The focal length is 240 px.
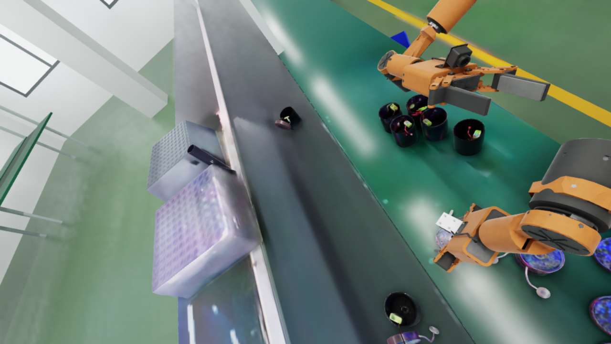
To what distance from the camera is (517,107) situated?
1.35 meters

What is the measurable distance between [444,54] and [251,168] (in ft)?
5.42

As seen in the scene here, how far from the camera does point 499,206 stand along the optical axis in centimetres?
52.8

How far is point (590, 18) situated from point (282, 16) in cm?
174.9

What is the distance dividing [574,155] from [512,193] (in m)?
0.36

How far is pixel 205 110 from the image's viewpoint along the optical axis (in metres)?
1.44

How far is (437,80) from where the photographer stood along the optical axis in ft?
1.20

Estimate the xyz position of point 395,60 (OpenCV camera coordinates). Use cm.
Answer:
(18.9, -23.5, 51.4)

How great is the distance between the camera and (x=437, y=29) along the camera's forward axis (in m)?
0.52

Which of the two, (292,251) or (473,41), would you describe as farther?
(473,41)

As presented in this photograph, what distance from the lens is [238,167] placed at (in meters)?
1.04

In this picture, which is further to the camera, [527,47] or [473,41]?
[473,41]

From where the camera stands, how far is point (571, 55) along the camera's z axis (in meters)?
1.34

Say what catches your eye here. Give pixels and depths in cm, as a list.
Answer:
- pale purple box (215, 212): 78.2 cm
- black cylindrical container (471, 145): 56.3 cm

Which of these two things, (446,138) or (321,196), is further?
(321,196)

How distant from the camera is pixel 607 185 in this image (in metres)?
0.20

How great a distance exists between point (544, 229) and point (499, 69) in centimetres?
25.5

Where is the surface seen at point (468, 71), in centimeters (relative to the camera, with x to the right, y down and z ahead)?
(25.1, -15.4, 37.7)
